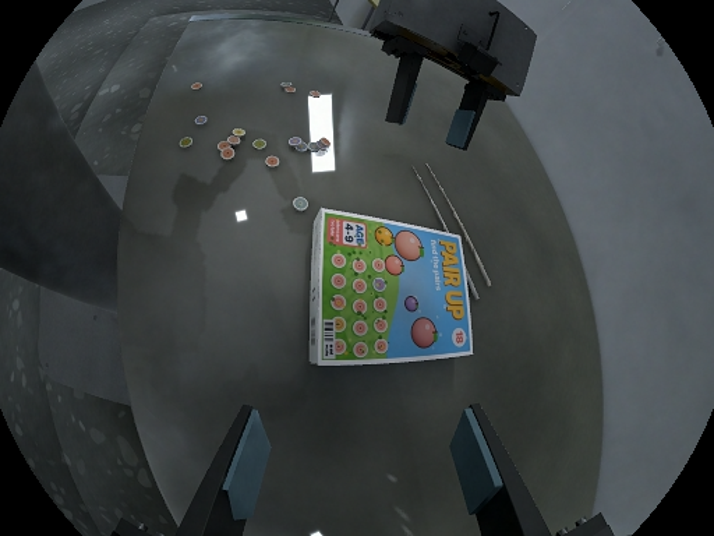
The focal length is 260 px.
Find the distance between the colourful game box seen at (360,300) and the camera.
Approximately 247 mm
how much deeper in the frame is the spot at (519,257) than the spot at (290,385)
Approximately 195 mm
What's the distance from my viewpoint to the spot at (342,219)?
Approximately 265 mm
